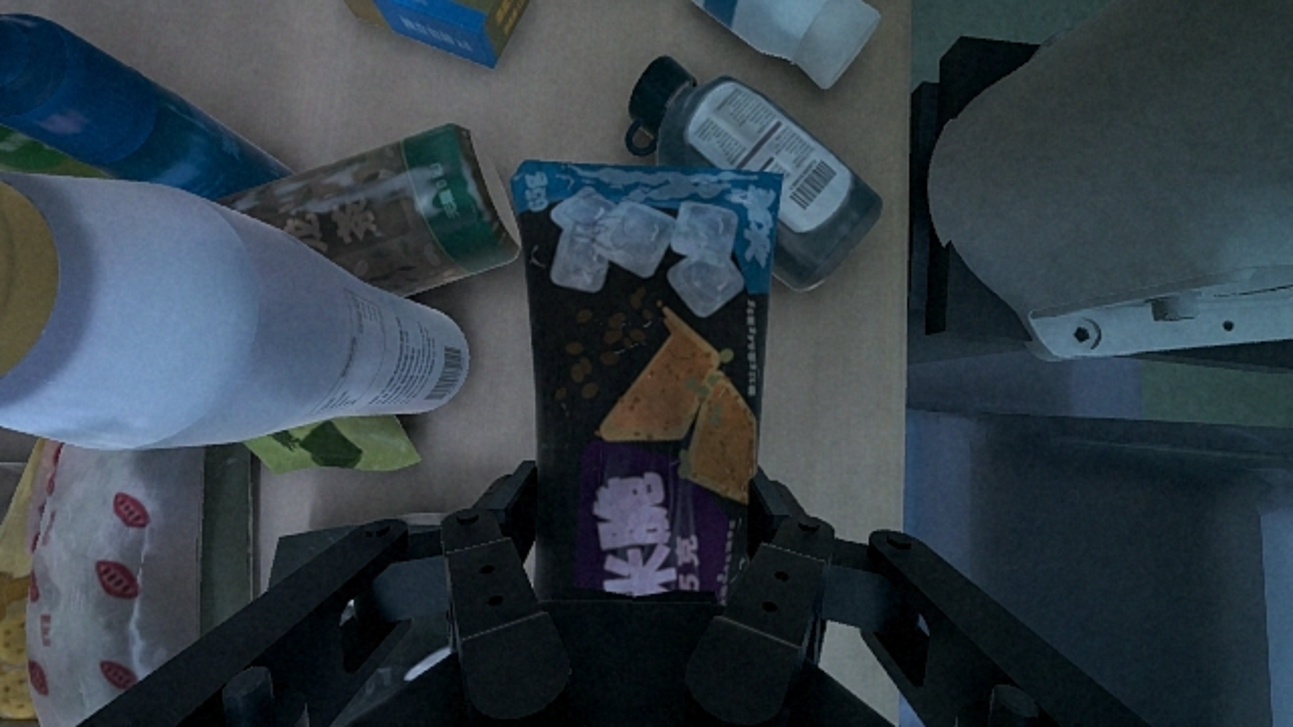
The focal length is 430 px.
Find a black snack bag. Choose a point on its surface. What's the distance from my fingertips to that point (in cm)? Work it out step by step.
Where the fingertips would meet: at (640, 491), depth ≈ 15.0 cm
Black snack bag: at (657, 505), depth ≈ 12.1 cm
Forward = object depth - fingertip depth = 12.1 - 15.0 = -2.9 cm
Right of the fingertips ≈ 0.5 cm
Down from the fingertips ≈ -0.4 cm
Straight-line distance = sqrt(forward^2 + right^2 + down^2) = sqrt((-2.9)^2 + 0.5^2 + (-0.4)^2) = 3.0 cm
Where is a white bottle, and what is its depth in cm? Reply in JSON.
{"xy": [196, 354], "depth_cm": 9.4}
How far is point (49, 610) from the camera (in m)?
0.181
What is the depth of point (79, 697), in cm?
18.3
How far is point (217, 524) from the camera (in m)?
0.214
